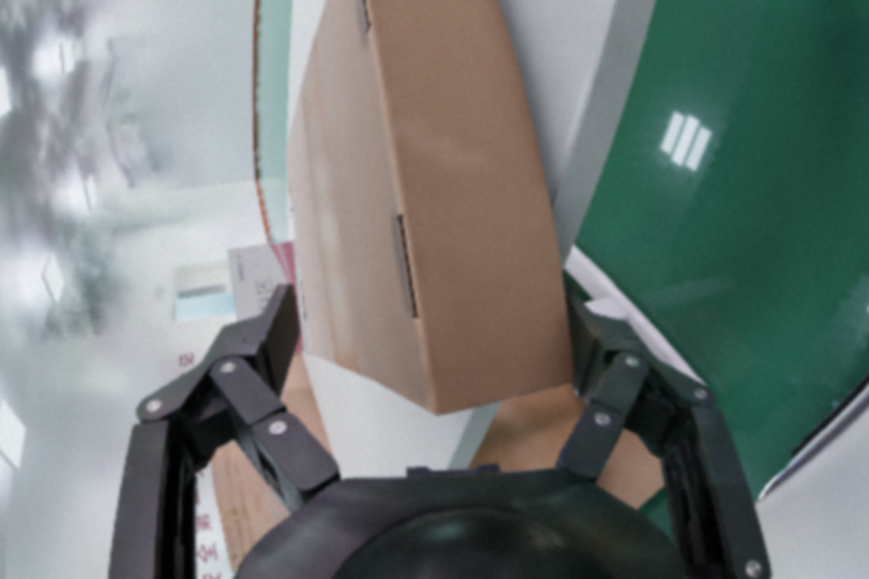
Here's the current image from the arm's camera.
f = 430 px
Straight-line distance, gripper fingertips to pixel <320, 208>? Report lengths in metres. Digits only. 0.090
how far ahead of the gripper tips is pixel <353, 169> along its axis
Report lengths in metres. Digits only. 0.014
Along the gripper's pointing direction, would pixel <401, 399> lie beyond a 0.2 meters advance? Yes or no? no
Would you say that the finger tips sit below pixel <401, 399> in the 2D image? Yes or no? no
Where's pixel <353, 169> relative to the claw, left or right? left
